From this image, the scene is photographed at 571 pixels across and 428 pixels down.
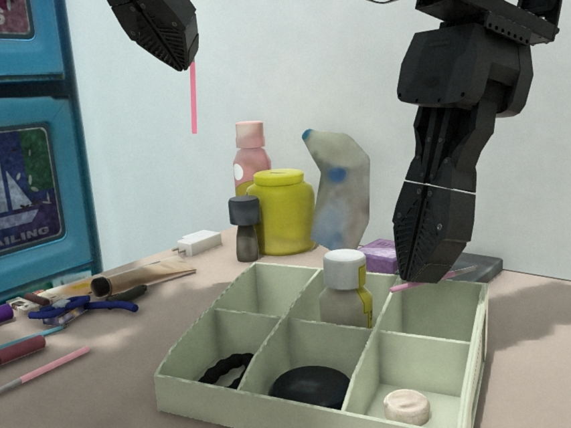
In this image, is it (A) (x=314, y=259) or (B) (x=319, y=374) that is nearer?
(B) (x=319, y=374)

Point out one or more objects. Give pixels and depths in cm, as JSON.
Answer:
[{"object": "grey pouch", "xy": [331, 230], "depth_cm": 73.8}, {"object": "beige cosmetic tube", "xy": [179, 269], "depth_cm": 69.9}, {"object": "small dark container", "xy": [246, 239], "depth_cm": 73.7}, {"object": "small bottle", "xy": [347, 281], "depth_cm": 44.5}]

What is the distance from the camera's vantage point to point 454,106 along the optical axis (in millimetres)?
383

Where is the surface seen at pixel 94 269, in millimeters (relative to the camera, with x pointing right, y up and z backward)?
(-426, -123, -1220)

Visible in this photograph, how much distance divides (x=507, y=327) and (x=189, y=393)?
12.00 inches

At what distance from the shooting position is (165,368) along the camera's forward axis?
0.41 meters

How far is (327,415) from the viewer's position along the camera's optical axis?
35.0cm

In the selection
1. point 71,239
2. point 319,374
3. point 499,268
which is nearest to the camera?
point 319,374

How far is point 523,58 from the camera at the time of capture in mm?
377

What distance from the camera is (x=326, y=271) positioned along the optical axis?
17.83 inches

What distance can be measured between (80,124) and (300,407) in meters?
0.95

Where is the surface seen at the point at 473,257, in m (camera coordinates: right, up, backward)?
(0.229, -0.053, -0.662)

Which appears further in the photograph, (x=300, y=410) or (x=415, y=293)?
(x=415, y=293)

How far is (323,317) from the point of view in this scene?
0.46 m

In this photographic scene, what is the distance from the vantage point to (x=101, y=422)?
0.40m

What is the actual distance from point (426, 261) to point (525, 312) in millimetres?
210

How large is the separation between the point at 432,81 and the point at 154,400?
0.32m

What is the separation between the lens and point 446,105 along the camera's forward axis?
38.3cm
